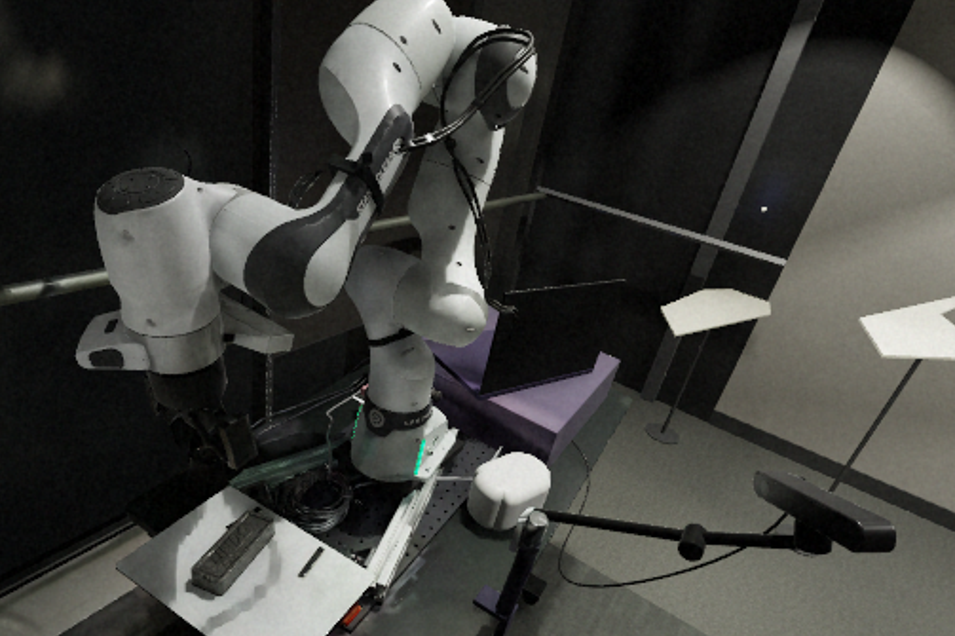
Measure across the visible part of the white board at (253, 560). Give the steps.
Physical size ≈ 20.0 cm
Opposite edges: (200, 631), (285, 520)
Size in pixels = √((285 - 200)² + (631 - 520)²) = 140 px
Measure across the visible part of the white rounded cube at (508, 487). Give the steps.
Physical size ≈ 16.4 cm
Opposite edges: (471, 512), (544, 465)
Size in pixels = √((544 - 471)² + (512 - 465)²) = 87 px
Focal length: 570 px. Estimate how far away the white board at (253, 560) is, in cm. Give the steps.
Distance = focal length · physical size / size in pixels = 570 · 20.0 / 140 = 81.4 cm
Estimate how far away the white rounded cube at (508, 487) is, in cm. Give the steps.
Distance = focal length · physical size / size in pixels = 570 · 16.4 / 87 = 107.4 cm
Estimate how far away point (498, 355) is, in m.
1.13
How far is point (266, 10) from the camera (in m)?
1.45
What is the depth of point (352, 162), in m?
0.55
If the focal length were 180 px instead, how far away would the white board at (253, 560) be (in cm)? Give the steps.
Distance = focal length · physical size / size in pixels = 180 · 20.0 / 140 = 25.7 cm
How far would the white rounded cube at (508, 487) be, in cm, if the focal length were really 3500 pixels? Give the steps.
Distance = focal length · physical size / size in pixels = 3500 · 16.4 / 87 = 659.8 cm
